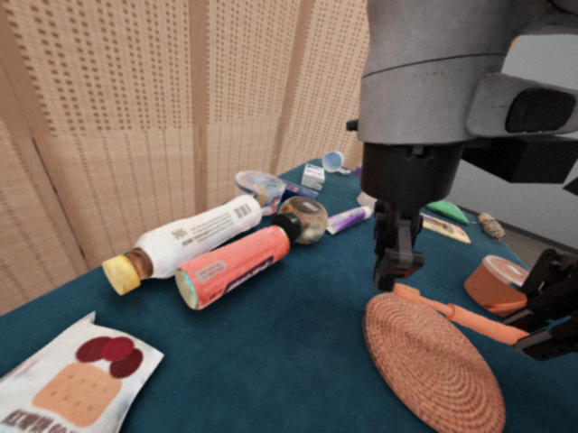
**Find the real distance, not the image one, between the red cylindrical can at [228, 272] and point [182, 176]. Answer in meters.**
0.871 m

**Who's farther from the camera here, the jar at [308, 215] or the red cylindrical can at [228, 272]?**
The jar

**For this image, determine the depth of point [97, 250]. Answer in meters.**
0.753 m

**The white bottle at [172, 245] vs point [304, 24]: is the first one nearer the camera? Write 1 for yes and 0 for no.**
1

**Distance from the white bottle at [172, 245] to the jar at [308, 215]? Answer in meters.**
0.206 m

**In this image, which is closer: point [182, 176] or point [265, 133]?**
Point [182, 176]

**Need to know the nearer one: point [144, 290] or point [356, 308].**
Point [144, 290]

**Please report the distance between the lens and point [186, 215]. Answer in meters.**
1.062 m

